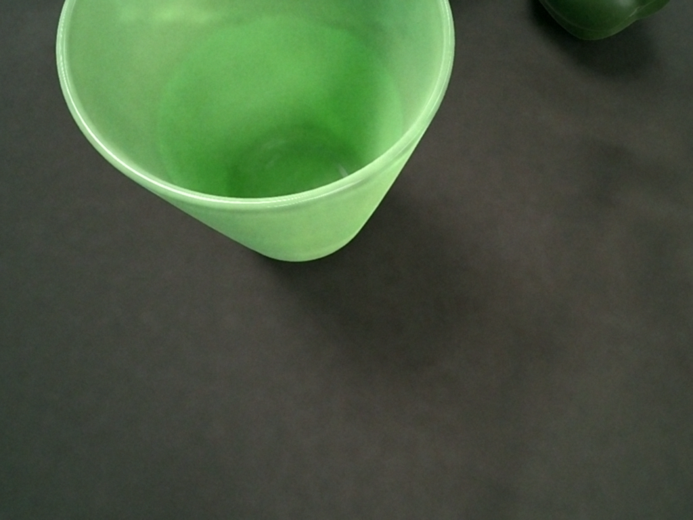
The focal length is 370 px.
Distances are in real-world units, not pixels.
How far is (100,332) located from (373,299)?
102 millimetres

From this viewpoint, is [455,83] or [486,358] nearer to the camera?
[486,358]

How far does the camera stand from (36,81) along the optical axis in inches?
6.38

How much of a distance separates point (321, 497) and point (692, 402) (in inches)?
5.45

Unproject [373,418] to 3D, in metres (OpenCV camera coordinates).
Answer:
(0.010, 0.056, 0.133)

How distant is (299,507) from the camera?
126 mm

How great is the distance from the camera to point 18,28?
168 mm

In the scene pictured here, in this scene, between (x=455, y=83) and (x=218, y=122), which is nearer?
(x=218, y=122)

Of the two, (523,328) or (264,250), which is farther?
(523,328)

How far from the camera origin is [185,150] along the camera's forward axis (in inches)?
4.40

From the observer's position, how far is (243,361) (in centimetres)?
13.6

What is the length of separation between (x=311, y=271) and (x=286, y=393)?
0.148 feet

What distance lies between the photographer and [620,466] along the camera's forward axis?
131 mm

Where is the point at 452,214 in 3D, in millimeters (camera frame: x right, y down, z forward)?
(43, -18, 152)

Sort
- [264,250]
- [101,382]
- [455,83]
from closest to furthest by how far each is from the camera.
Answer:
1. [264,250]
2. [101,382]
3. [455,83]

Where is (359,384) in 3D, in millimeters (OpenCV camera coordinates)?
(5, 45, 135)

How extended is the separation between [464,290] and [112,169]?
0.150 metres

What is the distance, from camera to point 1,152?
0.154m

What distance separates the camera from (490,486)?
128 mm

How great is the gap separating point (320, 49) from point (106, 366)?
0.132 m

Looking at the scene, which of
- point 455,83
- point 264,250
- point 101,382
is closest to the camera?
point 264,250

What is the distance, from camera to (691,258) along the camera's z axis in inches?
5.90

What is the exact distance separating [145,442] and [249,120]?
12.0 centimetres
